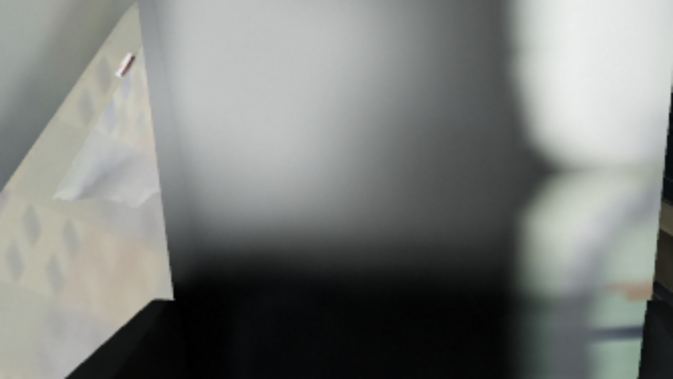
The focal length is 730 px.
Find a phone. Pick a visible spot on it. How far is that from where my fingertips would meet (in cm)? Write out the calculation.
Where the fingertips would meet: pixel (409, 327), depth: about 11.0 cm
Phone: pixel (434, 170), depth: about 10.0 cm
Ahead = object depth - fingertip depth = 10.0 - 11.0 = -1.0 cm
Right of the fingertips: about 0.3 cm
Down from the fingertips: about -2.3 cm
Straight-line distance = sqrt(ahead^2 + right^2 + down^2) = sqrt((-1.0)^2 + 0.3^2 + (-2.3)^2) = 2.5 cm
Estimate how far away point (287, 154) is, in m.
0.100
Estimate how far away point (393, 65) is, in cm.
9.6
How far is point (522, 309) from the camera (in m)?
0.106
